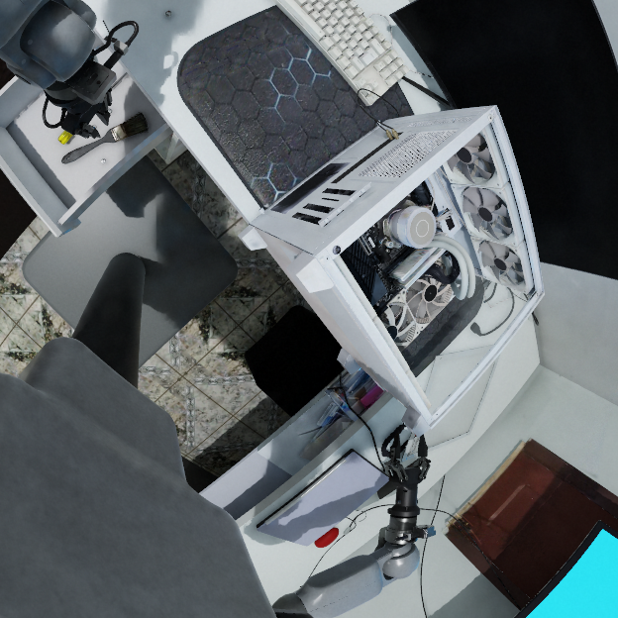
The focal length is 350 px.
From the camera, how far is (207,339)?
150.1 centimetres

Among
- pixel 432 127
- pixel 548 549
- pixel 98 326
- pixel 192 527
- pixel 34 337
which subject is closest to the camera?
pixel 192 527

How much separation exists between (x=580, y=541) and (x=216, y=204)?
6.087 ft

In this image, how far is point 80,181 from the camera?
0.578 metres

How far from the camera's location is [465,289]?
0.515 m

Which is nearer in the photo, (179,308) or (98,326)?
(98,326)

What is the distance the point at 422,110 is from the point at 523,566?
1.399 metres

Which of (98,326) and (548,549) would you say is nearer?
(98,326)

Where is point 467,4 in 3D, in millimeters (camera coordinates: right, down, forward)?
(252, -463, 348)

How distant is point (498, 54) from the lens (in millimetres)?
398

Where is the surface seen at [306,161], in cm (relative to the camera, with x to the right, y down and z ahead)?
(-0.4, -26.1, 58.1)

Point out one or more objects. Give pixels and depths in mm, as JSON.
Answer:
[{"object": "closed laptop", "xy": [310, 505], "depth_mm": 878}, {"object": "white pc case", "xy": [366, 259], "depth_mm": 561}, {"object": "dark grey desk mat", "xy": [283, 123], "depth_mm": 538}, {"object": "black handled paint brush", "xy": [122, 131], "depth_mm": 572}]

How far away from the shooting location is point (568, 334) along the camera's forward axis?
0.976 metres

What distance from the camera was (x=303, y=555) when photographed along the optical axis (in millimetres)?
1018

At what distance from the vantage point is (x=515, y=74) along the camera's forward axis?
0.408 m

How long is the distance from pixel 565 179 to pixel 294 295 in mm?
1253

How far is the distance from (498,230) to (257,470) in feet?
3.184

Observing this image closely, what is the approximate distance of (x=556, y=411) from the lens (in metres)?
1.102
